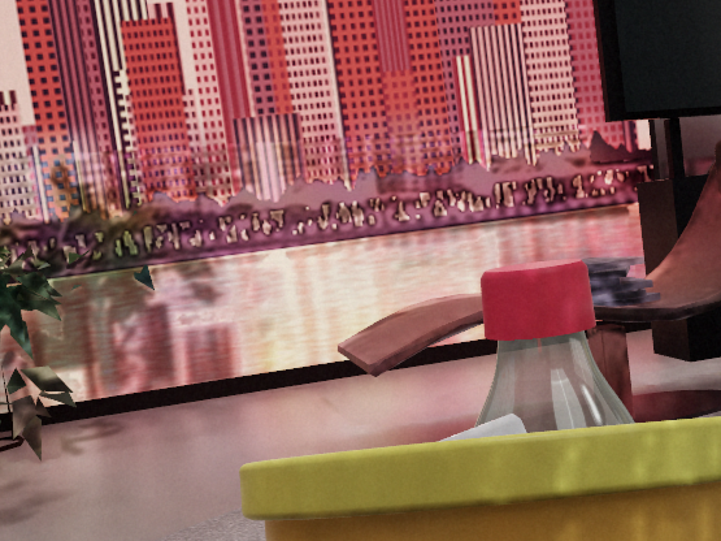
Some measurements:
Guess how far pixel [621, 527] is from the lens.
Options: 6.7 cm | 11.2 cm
11.2 cm
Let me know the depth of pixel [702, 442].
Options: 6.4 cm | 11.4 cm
11.4 cm
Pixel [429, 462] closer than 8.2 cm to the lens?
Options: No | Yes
No
